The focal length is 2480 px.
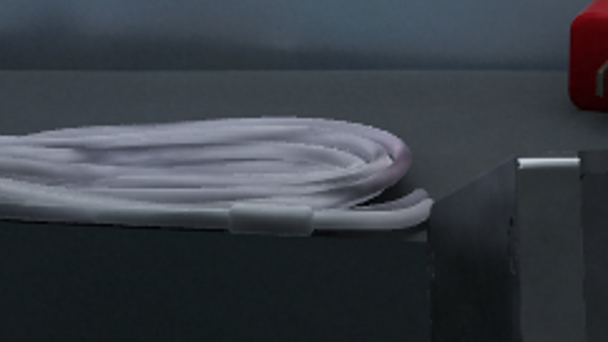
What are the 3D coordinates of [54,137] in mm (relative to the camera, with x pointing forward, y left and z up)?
(559, 56, 8)

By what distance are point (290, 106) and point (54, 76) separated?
0.231ft

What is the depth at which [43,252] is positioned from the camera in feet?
1.655

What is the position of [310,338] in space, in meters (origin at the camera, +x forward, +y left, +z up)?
(0.457, -0.001, -0.031)

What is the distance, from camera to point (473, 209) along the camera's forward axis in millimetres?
263

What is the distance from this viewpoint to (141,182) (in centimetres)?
54.5

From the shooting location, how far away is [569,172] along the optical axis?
0.231 m

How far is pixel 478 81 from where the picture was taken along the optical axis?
2.136ft

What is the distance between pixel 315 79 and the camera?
25.80 inches

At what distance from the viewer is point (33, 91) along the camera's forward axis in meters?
0.646

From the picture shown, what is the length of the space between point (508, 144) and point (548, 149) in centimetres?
1.0

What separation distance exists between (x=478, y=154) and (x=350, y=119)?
0.043 m

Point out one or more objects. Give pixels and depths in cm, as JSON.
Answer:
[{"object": "white coiled cable", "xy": [69, 164], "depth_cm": 54.7}]

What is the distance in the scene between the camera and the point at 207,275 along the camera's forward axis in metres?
0.490

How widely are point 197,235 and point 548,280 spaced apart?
28.7 cm
